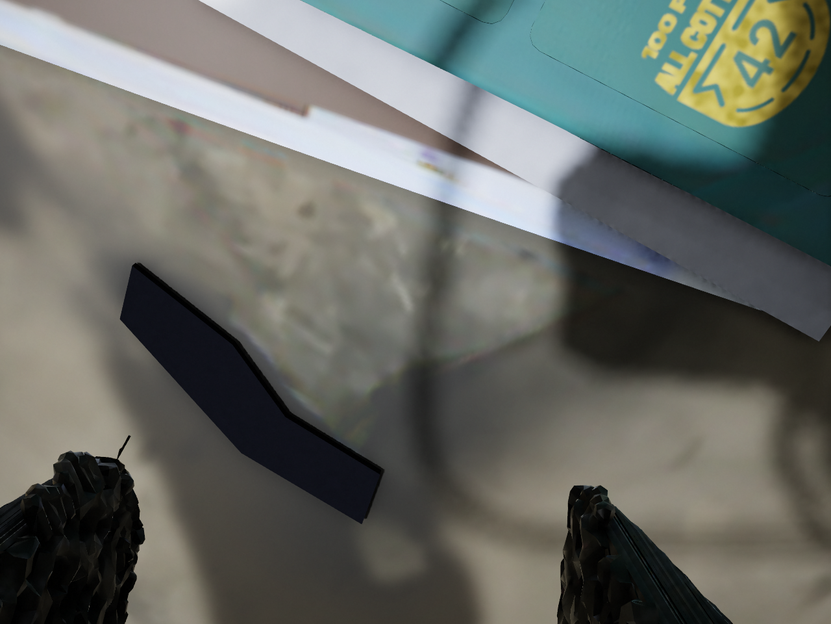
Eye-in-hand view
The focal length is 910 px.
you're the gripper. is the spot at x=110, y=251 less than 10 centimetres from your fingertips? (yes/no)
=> no
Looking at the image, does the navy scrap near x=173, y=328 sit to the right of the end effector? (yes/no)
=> no
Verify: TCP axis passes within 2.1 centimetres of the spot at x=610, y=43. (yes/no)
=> no
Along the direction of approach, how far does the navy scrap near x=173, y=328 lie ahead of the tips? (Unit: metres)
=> 0.160 metres
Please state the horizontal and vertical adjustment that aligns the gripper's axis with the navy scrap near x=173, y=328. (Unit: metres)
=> left: 0.073 metres; down: 0.076 metres
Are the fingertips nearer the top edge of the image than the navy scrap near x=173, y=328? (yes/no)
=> no
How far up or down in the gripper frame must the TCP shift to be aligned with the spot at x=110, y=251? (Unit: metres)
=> down: 0.054 metres
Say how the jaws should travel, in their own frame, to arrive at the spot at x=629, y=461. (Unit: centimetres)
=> right: 6.8 centimetres; down: 11.6 centimetres; forward: 15.1 centimetres
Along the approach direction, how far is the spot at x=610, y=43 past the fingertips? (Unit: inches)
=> 5.1 inches
